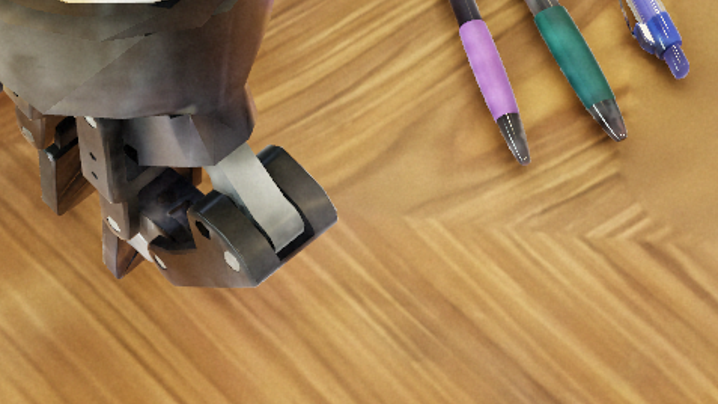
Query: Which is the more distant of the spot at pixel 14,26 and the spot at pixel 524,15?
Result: It's the spot at pixel 524,15.
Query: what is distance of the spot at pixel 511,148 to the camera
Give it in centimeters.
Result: It's roughly 52.2cm from the lens.
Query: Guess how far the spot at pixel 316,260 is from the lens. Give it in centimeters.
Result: The camera is 50.1cm from the spot at pixel 316,260.
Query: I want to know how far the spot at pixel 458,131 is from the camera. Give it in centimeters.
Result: It's 52.9cm away.
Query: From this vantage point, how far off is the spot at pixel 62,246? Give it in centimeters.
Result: Depth: 49.0cm.
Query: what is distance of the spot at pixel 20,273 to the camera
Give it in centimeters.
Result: About 48.4cm from the camera.
